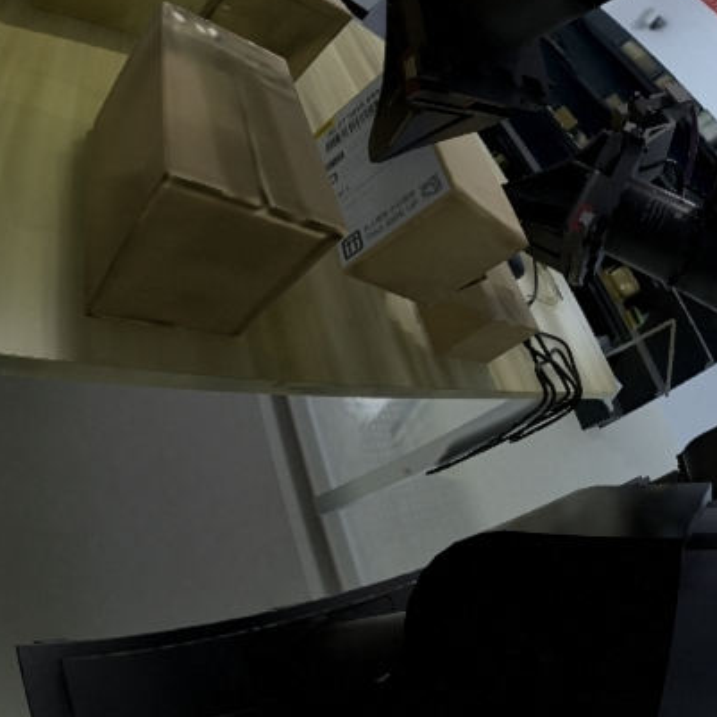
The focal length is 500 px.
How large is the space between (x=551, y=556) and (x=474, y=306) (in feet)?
0.941

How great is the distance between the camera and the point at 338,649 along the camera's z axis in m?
0.152

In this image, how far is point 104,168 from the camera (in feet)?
0.676

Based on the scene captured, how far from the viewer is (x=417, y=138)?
22.8 cm

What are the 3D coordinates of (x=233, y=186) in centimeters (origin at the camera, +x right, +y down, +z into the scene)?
(-4.4, -5.9, 16.5)

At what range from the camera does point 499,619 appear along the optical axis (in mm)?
87

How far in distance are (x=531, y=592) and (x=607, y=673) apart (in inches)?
0.98

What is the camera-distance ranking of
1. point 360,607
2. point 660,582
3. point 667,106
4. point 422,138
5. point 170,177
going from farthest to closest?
point 667,106 > point 422,138 > point 360,607 > point 170,177 > point 660,582

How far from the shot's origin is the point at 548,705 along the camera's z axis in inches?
2.96

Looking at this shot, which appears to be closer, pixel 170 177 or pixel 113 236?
pixel 170 177

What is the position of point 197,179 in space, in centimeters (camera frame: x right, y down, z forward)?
(-5.4, -5.9, 15.4)

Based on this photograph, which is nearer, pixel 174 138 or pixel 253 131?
pixel 174 138

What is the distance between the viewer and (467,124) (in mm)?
213

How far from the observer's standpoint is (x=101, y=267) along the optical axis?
185 millimetres

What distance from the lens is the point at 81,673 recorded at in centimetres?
11.7

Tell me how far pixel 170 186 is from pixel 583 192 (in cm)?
23.6

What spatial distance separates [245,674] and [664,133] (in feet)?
1.279
